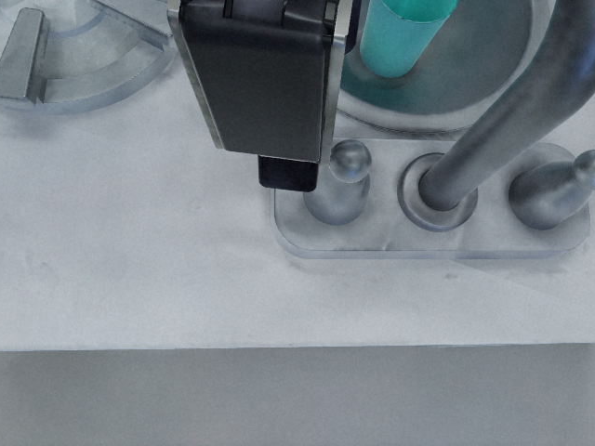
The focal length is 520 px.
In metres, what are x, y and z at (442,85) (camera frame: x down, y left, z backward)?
(-0.090, -0.095, -0.340)

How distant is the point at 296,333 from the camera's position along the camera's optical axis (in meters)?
0.24

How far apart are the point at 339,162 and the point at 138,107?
12.2 centimetres

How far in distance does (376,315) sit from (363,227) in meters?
0.04

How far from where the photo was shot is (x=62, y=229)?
0.25m

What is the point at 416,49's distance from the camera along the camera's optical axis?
31.4cm

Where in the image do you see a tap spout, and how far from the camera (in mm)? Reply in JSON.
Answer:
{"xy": [509, 120], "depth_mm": 159}

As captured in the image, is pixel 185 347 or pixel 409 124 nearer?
pixel 185 347

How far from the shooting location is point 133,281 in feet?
0.80

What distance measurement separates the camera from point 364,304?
24.9 centimetres

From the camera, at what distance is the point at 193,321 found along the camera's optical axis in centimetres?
24.1

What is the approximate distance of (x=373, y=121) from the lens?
0.885ft

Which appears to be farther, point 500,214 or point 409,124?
point 409,124

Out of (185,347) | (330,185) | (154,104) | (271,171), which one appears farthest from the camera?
(154,104)

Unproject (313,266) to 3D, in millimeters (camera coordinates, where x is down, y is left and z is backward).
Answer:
(21, -8, -252)

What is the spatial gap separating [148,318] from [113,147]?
0.09 m

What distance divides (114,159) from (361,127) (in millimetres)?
124

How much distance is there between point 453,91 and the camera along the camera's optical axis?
0.33 metres

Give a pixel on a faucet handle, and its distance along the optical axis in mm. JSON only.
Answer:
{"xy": [570, 188], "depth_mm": 218}
